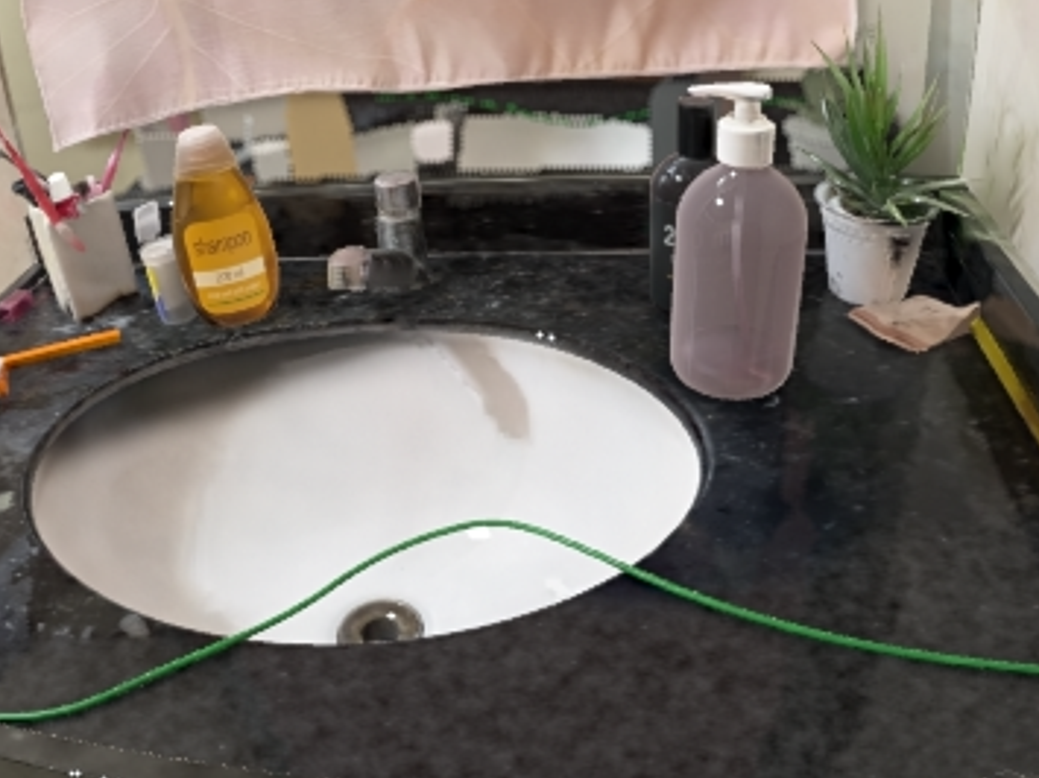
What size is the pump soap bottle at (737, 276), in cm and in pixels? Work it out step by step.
Actual size ≈ 13.0 cm
Edges: (730, 397), (745, 166)
Size in the image = sqrt((745 - 730)^2 + (397 - 166)^2) = 231 px
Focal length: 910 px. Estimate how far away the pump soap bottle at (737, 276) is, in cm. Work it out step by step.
Distance from the camera = focal length * actual size / size in the image = 910 * 13.0 / 231 = 51.2 cm
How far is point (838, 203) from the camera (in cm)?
60.8
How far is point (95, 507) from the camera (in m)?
0.545
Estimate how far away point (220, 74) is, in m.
0.620
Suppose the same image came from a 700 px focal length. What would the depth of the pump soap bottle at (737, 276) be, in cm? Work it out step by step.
Distance from the camera = focal length * actual size / size in the image = 700 * 13.0 / 231 = 39.4 cm
